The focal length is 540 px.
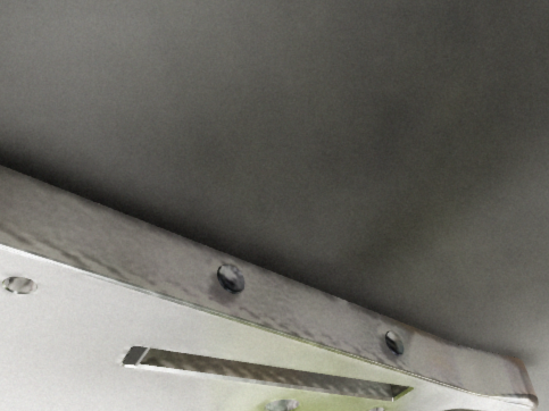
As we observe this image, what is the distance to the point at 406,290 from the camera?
0.574 feet

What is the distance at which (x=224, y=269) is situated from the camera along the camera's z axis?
149 mm

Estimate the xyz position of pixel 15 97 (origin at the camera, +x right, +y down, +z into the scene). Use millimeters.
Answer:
(-50, -21, 112)

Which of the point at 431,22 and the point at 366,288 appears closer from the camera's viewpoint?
the point at 431,22

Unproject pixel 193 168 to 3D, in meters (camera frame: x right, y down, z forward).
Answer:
(-0.018, -0.008, 0.129)

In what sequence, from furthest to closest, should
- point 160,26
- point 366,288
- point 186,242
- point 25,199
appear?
1. point 366,288
2. point 186,242
3. point 25,199
4. point 160,26

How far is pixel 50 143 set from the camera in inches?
4.75

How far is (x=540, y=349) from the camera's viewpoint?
0.714 feet

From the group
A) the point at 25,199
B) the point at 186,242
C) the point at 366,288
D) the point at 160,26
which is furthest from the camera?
the point at 366,288

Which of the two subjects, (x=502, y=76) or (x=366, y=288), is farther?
(x=366, y=288)

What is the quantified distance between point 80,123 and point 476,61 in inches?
3.27

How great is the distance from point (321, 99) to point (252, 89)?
0.048 ft

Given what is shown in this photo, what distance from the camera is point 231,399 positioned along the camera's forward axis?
0.584ft

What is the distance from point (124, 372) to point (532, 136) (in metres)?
0.13

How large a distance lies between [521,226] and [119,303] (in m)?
0.11

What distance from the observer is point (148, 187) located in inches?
5.21

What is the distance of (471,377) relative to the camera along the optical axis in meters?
0.20

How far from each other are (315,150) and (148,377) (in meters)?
0.09

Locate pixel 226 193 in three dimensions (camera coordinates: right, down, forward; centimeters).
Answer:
(-1.2, -0.3, 13.6)

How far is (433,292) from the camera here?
0.18 m

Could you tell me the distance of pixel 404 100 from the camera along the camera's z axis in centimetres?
11.7

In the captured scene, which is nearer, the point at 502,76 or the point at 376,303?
the point at 502,76
